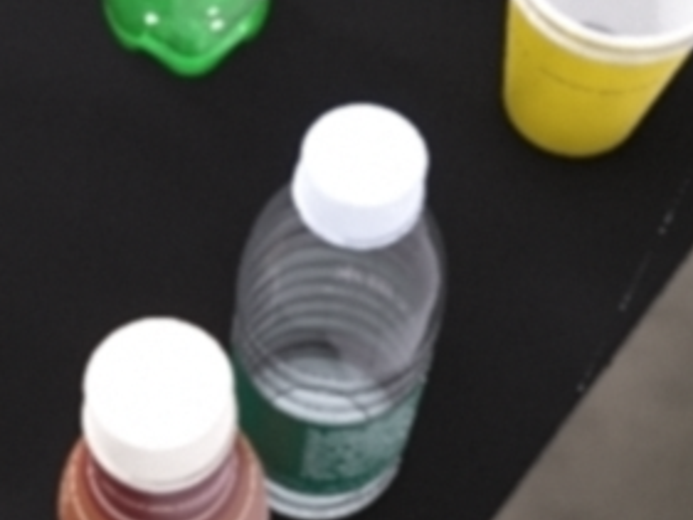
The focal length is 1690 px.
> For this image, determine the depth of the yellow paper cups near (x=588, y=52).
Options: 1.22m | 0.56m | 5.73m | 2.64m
0.56m
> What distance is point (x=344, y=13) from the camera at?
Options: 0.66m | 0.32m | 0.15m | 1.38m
0.66m
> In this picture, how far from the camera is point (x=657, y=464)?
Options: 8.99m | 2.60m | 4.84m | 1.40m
1.40m
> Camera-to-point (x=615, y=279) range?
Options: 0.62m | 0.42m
0.62m
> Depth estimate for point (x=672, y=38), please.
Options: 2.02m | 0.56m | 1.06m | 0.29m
0.56m
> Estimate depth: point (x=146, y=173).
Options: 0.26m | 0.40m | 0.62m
0.62m
